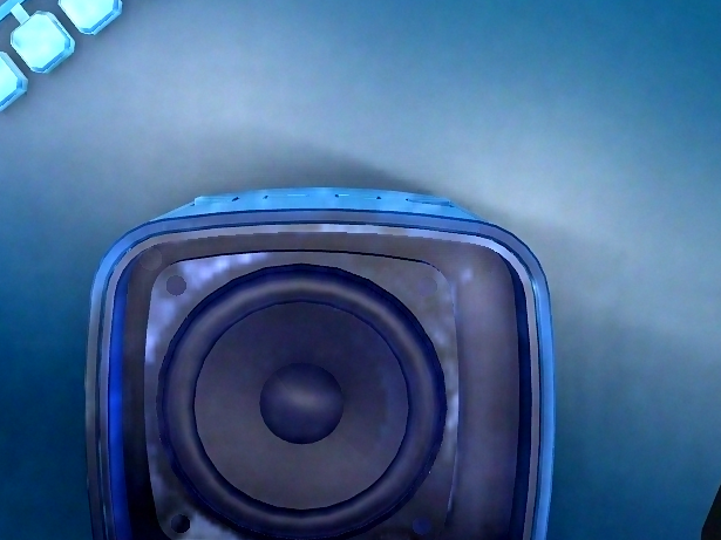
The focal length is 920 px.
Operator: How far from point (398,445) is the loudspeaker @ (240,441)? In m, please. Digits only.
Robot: 0.026
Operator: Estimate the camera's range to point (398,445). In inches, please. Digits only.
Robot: 6.0
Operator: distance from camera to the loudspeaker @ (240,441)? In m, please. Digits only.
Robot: 0.154
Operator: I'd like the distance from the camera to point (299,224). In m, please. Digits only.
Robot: 0.141
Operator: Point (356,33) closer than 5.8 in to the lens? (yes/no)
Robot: no
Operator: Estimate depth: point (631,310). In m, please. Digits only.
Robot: 0.210
